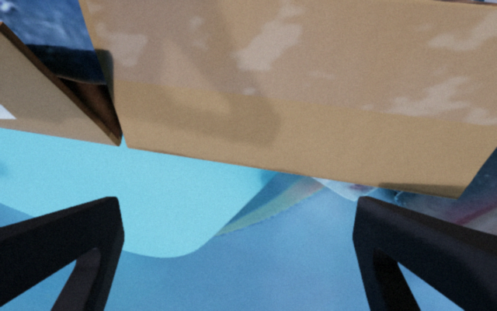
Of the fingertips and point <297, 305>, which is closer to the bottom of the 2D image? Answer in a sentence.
Point <297, 305> is nearer the bottom of the 2D image than the fingertips.
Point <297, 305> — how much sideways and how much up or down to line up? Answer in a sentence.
The horizontal and vertical correction to target point <297, 305> is 5.3cm right and 22.5cm down.
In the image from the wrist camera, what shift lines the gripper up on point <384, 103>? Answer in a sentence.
In the wrist camera view, aligning the jaws with point <384, 103> takes a move of 4.2cm right and 2.8cm up.
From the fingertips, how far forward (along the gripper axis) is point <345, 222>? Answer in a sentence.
Along where the gripper points, the separation between its tips and point <345, 222> is 28.5cm.
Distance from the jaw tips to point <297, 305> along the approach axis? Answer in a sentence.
Only counting the approach direction, point <297, 305> is forward of the fingertip plane by 17.4cm.
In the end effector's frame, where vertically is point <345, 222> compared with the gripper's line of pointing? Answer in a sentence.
The TCP, moving up or down in the tool frame to center on point <345, 222>, needs to go 20.3cm down.
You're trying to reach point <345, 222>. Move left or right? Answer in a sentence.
In this image, point <345, 222> sits on the gripper's right.
